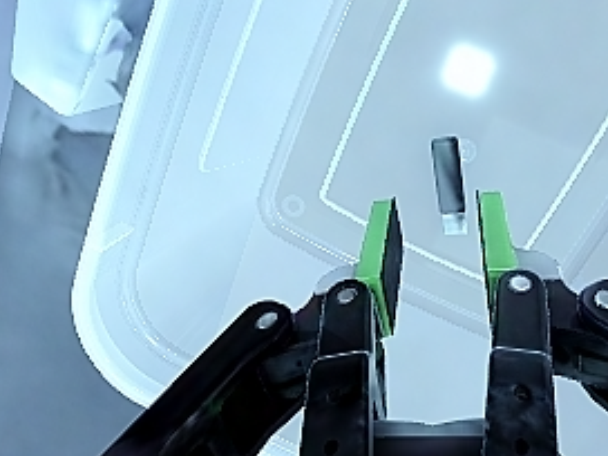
Estimate the true distance between the surface at x=338, y=423 and the memory stick located at x=450, y=195. Give it in centimetres. 15.7 centimetres.
Check whether the surface at x=289, y=369 lies at a greater depth than the memory stick located at x=450, y=195. No.
Determine whether the surface at x=30, y=262 is positioned at a distance of less than 110 centimetres from the camera. No.
How far away does the surface at x=215, y=347 sit from the point where this was shot? Give it in centimetres. 12.2 centimetres.
Depth of the surface at x=374, y=242 from the viewer? Give it in centimetres. 13.8 centimetres.
